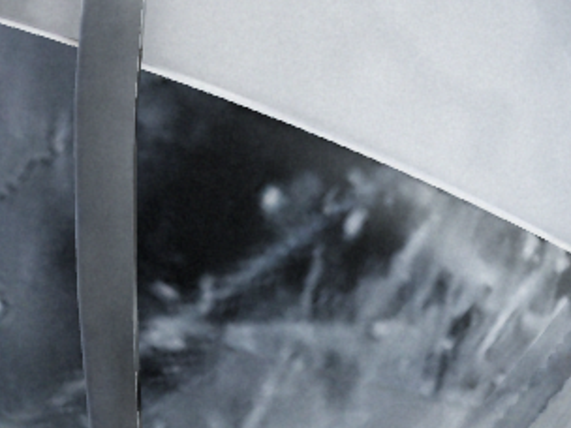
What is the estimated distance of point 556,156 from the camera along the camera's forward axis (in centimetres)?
8.8

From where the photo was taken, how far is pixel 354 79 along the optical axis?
77 mm

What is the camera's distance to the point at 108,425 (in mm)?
58

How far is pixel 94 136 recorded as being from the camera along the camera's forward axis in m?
0.051

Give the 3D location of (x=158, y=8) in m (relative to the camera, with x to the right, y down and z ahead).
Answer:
(-0.016, -0.028, 0.069)

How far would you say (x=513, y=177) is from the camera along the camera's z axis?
0.286 feet

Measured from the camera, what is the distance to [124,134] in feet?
0.168

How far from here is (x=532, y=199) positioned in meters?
0.089

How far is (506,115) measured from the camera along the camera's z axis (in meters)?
0.084

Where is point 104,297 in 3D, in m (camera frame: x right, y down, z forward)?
(-0.019, 0.009, 0.055)

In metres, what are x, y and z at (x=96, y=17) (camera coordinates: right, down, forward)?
(-0.018, -0.019, 0.048)

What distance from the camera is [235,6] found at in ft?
0.232
